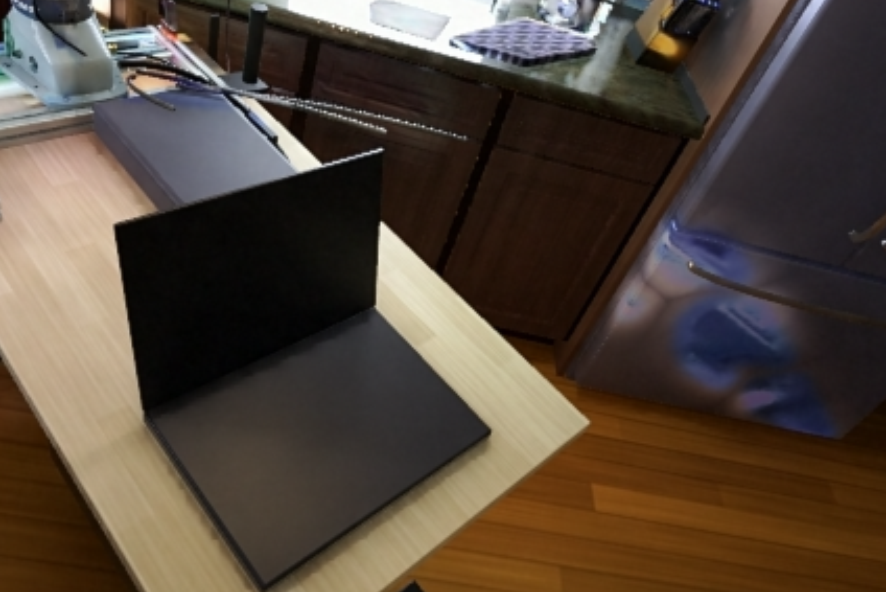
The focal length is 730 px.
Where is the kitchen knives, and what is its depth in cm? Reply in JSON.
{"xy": [686, 19], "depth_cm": 171.9}
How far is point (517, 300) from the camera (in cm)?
209.9
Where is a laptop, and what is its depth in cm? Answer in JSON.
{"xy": [341, 388], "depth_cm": 96.3}
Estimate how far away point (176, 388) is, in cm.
87.7
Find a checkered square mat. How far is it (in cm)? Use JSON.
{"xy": [513, 34], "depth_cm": 171.4}
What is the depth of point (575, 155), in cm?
177.0
